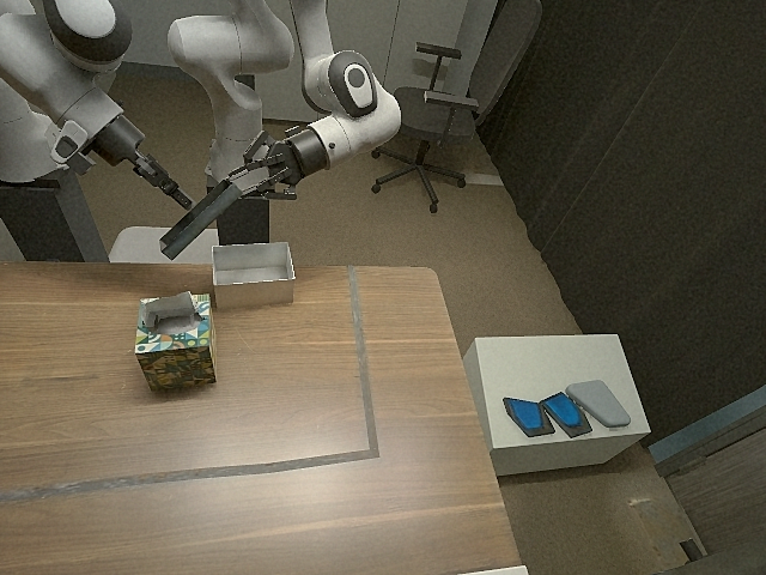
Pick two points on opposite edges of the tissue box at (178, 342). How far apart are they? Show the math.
Real size: about 13.3 cm
Endpoints: (135, 346), (215, 339)
Size in the image = sqrt((215 - 135)^2 + (346 - 339)^2) = 80 px
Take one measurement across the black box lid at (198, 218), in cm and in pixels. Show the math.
Real size: about 16.1 cm
Endpoints: (162, 253), (235, 183)
Size in the image = sqrt((235 - 162)^2 + (253 - 183)^2) = 101 px
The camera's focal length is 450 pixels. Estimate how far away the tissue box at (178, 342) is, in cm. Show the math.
Depth = focal length * real size / size in the image = 450 * 13.3 / 80 = 74.8 cm
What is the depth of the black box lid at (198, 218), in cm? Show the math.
Depth = focal length * real size / size in the image = 450 * 16.1 / 101 = 71.7 cm
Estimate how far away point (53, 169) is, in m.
1.07
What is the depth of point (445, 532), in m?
0.74
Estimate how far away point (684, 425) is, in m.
1.70
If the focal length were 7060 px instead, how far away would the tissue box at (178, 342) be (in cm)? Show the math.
Depth = focal length * real size / size in the image = 7060 * 13.3 / 80 = 1173.7 cm
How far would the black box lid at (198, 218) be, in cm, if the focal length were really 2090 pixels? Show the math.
Depth = focal length * real size / size in the image = 2090 * 16.1 / 101 = 333.2 cm
